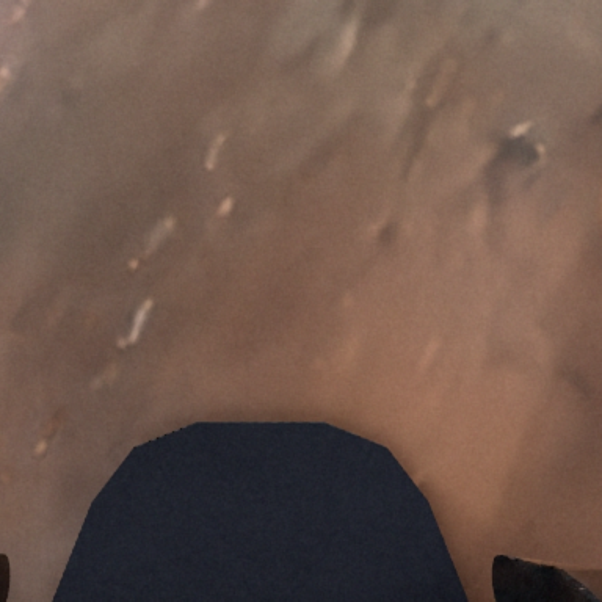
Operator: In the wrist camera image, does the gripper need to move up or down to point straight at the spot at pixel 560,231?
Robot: Up
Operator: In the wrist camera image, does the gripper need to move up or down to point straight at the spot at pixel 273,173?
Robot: Up
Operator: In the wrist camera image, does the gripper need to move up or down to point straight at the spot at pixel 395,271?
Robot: Up
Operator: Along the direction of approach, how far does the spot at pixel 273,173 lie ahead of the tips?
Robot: ~1.3 centimetres
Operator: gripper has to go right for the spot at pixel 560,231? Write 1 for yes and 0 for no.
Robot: 1
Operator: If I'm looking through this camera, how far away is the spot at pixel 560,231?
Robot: ~17.7 centimetres
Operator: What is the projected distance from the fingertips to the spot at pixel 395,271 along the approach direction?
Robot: ~1.3 centimetres
